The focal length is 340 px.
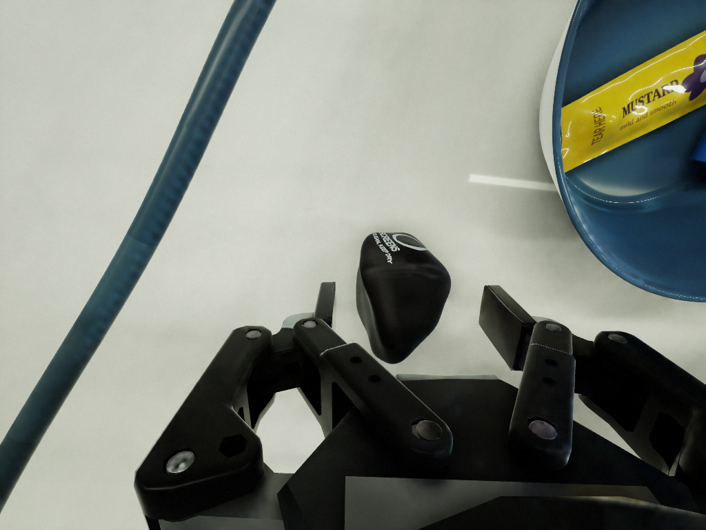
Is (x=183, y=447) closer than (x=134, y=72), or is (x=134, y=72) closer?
(x=183, y=447)

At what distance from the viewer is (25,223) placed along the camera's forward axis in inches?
7.82

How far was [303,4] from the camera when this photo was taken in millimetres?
164

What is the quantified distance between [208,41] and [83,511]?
36.6 cm

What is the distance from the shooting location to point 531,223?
0.668ft

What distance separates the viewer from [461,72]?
0.175 m

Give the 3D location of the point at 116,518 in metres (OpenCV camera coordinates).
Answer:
(-0.198, 0.213, 0.288)

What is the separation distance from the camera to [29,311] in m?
0.219

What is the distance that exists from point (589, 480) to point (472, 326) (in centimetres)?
16.2

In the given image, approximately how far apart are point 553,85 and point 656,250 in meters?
0.109

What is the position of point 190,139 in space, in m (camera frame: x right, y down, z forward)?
(-0.046, -0.035, 0.097)

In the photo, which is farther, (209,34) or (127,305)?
(127,305)

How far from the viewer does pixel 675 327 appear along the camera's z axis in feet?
0.757

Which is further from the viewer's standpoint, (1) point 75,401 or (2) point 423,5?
(1) point 75,401

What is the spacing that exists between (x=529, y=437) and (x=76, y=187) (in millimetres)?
240

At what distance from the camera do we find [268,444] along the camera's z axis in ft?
0.858

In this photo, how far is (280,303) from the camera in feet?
0.720
